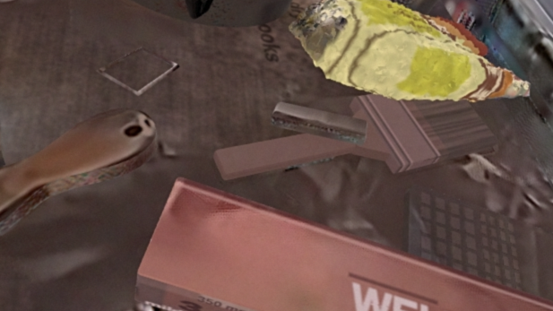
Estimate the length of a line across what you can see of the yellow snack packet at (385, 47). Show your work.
True size ~ 22.4 cm
Edge pixels: (296, 19), (529, 94)
Size in pixels = sqrt((529 - 296)**2 + (94 - 19)**2) = 245 px
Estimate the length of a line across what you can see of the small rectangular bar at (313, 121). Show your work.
True size ~ 7.1 cm
Edge pixels: (273, 112), (366, 133)
Size in pixels = sqrt((366 - 273)**2 + (133 - 112)**2) = 95 px
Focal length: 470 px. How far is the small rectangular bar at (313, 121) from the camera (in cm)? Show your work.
Depth = focal length * true size / size in pixels = 470 * 7.1 / 95 = 35.1 cm
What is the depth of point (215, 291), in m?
0.231
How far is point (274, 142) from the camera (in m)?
0.335
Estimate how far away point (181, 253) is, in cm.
23.7
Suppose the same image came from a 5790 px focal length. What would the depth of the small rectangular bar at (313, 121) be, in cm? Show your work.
Depth = focal length * true size / size in pixels = 5790 * 7.1 / 95 = 432.7 cm
